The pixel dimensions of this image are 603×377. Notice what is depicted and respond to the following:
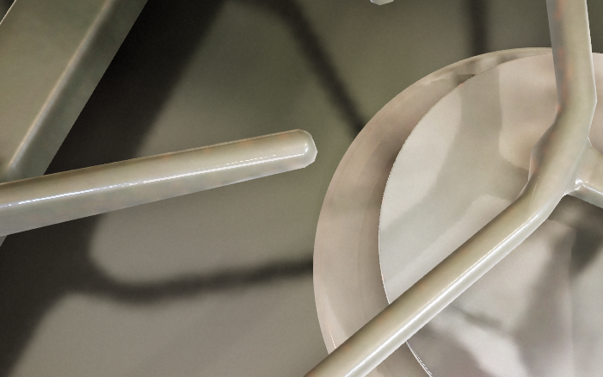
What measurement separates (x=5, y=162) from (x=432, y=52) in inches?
3.78

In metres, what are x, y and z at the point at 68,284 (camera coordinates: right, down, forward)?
(-0.051, 0.021, 0.173)

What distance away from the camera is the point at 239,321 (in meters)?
0.168

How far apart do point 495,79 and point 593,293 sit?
44mm

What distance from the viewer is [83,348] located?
0.555ft

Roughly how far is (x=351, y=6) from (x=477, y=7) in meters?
0.030

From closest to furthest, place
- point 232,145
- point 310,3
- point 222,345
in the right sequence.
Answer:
point 232,145
point 222,345
point 310,3

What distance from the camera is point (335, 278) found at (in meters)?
0.167

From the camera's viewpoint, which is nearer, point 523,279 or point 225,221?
point 523,279

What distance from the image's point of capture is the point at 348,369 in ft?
0.360

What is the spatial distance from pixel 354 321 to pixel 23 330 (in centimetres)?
7.2

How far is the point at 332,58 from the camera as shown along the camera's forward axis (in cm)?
18.2

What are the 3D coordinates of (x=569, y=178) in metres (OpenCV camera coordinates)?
(0.041, -0.001, 0.116)

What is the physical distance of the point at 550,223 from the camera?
0.138m

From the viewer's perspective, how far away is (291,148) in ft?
0.392

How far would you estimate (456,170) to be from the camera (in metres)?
0.143

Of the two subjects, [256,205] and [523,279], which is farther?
[256,205]
